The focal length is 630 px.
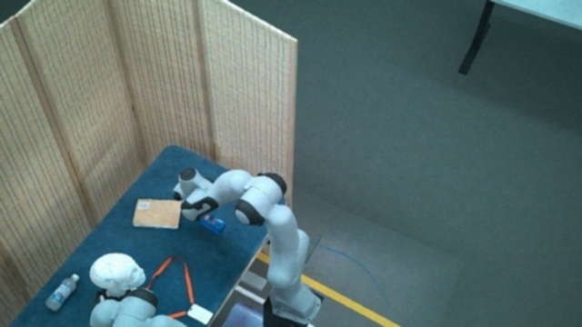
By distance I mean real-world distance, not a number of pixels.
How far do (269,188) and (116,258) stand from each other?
2.364 feet

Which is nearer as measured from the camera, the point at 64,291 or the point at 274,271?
the point at 274,271

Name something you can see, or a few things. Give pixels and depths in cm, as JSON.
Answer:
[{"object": "clear plastic water bottle", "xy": [58, 298], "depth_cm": 262.0}, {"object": "white badge", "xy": [205, 318], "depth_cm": 264.3}, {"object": "blue box", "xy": [215, 222], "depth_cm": 277.1}, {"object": "brown spiral notebook", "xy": [147, 214], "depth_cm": 294.7}]

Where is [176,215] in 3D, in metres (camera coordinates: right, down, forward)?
(-0.537, 0.246, 2.951)

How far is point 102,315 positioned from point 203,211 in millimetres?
565

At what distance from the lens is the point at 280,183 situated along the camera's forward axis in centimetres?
224.5

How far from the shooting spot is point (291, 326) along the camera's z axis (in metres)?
2.73

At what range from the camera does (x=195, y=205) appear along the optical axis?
7.967 ft

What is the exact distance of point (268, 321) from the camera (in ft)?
9.21

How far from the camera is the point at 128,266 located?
8.109ft

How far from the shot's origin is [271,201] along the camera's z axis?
2215mm

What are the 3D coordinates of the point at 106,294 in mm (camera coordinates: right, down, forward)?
(-770, 550, 2625)

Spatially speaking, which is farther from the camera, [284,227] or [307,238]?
[307,238]

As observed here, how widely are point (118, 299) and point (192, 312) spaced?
1.024 ft

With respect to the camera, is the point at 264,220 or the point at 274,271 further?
the point at 274,271

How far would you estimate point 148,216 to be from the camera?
2.94m

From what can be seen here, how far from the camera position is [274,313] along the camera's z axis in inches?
104.38

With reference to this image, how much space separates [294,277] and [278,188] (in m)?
0.38
